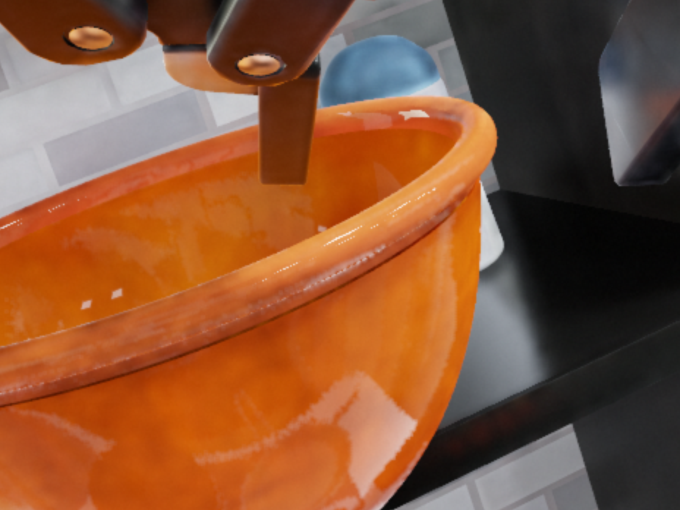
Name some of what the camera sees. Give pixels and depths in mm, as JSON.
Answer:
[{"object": "orange bowl", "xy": [172, 390], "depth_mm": 130}]

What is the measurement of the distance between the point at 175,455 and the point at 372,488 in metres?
0.034

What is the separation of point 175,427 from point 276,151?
0.041 m

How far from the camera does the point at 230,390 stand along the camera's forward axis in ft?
0.435

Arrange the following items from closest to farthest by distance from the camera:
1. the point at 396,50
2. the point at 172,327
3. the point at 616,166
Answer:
the point at 172,327 < the point at 616,166 < the point at 396,50

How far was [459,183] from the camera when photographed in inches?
5.67

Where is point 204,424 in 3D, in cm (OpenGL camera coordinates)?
(-1.6, -2.0, -13.4)

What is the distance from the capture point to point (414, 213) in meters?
0.137

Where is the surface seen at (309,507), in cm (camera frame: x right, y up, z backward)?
(-0.4, -3.3, -14.9)

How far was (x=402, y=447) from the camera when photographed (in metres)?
0.157

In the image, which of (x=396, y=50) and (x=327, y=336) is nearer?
(x=327, y=336)

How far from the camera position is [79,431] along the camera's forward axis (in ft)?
0.433

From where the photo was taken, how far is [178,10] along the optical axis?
0.121m

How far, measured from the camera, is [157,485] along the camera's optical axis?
137mm

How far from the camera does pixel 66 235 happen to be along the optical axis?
0.718 feet

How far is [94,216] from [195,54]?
97mm

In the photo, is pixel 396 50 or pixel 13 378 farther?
pixel 396 50

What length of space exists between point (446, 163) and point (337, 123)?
0.068 metres
